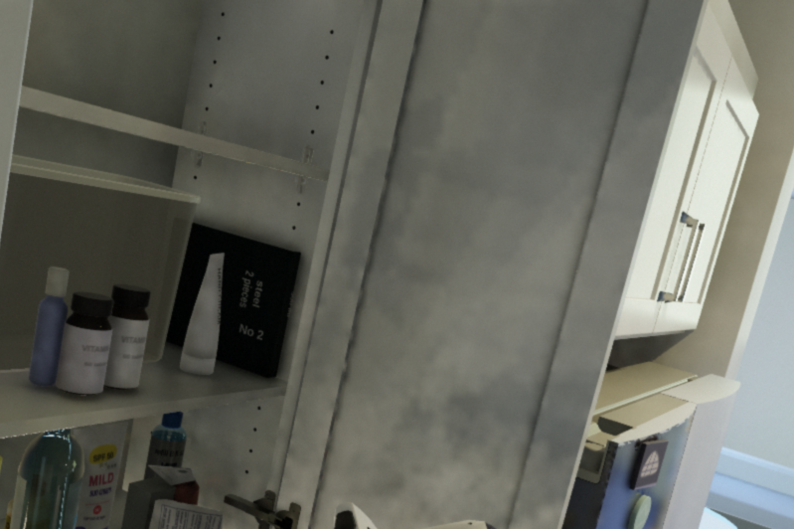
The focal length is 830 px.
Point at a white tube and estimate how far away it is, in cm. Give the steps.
Position in the image: (200, 333)
Edge pixels: (195, 373), (217, 253)
Span in the image = sqrt((217 - 195)**2 + (373 - 253)**2) = 122 px
True span ~ 15.5 cm
Depth = focal length * true span / span in the image = 830 * 15.5 / 122 = 105.5 cm
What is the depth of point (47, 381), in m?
0.866
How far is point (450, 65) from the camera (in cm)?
98.4
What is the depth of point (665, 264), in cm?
137.4
